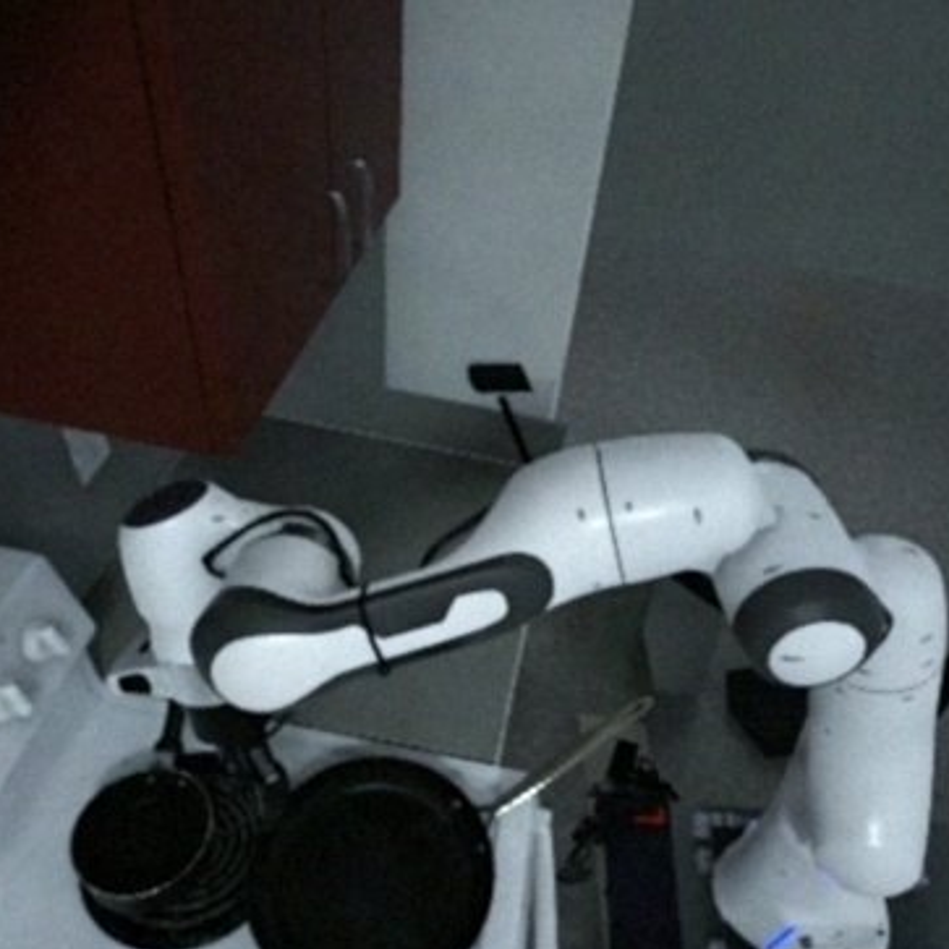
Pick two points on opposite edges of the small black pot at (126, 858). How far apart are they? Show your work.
Real size ≈ 14.0 cm
Edge pixels: (112, 781), (211, 859)
Size in pixels = √((211 − 112)² + (859 − 781)²) = 126 px
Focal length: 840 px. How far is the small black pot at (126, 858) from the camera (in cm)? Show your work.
Distance = focal length × real size / size in pixels = 840 × 14.0 / 126 = 93.3 cm
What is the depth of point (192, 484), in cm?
65.9
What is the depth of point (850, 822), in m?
0.775
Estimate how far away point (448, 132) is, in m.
1.099
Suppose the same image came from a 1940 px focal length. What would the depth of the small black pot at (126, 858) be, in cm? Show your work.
Distance = focal length × real size / size in pixels = 1940 × 14.0 / 126 = 215.6 cm
